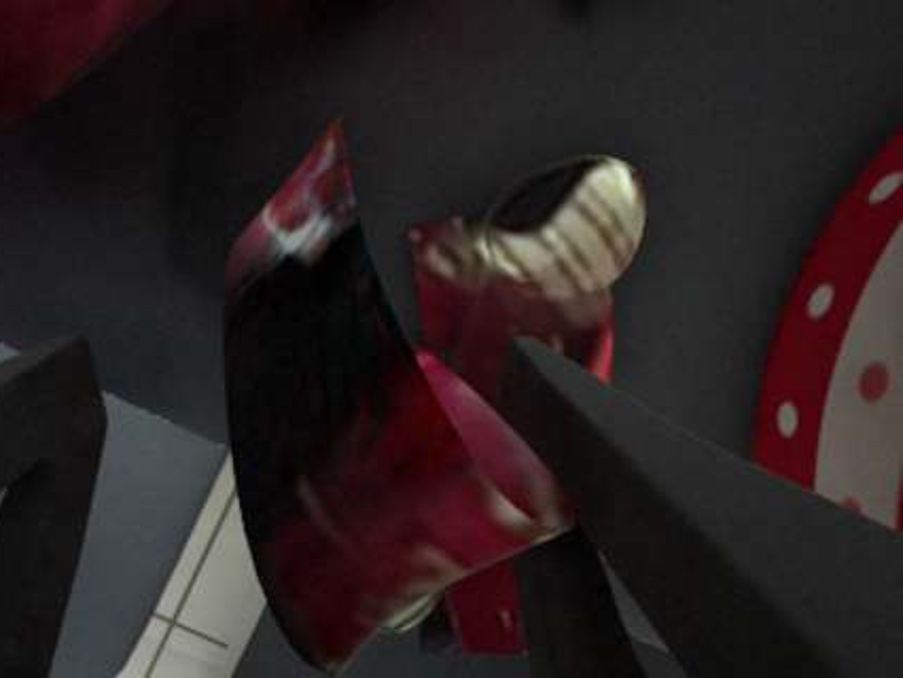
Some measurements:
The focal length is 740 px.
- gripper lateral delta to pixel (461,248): right: 24 millimetres
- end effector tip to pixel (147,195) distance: 56 millimetres
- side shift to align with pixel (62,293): left: 45 millimetres
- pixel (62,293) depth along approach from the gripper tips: 40 millimetres
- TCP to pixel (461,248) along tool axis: 34 millimetres
